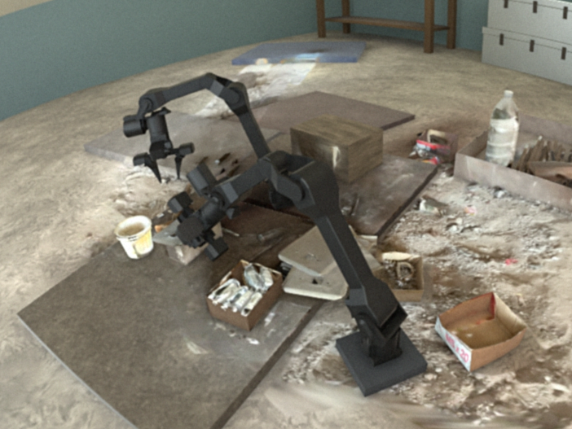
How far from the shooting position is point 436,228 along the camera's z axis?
3.851ft

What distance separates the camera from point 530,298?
0.901 m

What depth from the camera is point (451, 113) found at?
2.022 metres

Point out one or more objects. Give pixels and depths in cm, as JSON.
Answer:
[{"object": "brown wooden block", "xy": [338, 137], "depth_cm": 137.2}, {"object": "small carton", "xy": [448, 142], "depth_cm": 164.2}, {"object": "open cardboard box", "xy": [398, 256], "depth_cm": 105.5}, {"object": "cover plate", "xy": [333, 293], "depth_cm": 89.1}]

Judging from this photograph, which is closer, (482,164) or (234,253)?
(234,253)

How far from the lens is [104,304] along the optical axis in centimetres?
97.9

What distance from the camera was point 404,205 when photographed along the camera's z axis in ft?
4.141

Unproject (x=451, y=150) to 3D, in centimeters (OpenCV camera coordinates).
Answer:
(65.4, -25.9, 153.9)

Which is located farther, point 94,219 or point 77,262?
point 94,219

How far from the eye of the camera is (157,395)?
0.740 meters

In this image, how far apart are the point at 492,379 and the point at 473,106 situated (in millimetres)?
1808

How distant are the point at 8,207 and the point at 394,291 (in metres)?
1.677

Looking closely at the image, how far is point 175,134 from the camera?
76.53 inches

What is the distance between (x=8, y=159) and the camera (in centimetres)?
218.4

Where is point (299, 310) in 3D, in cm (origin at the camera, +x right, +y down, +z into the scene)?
(2.9, 21.5, 91.0)

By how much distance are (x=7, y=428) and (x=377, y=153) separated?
4.572 feet

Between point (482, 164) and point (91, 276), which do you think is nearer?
point (91, 276)

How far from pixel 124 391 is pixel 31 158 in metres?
1.926
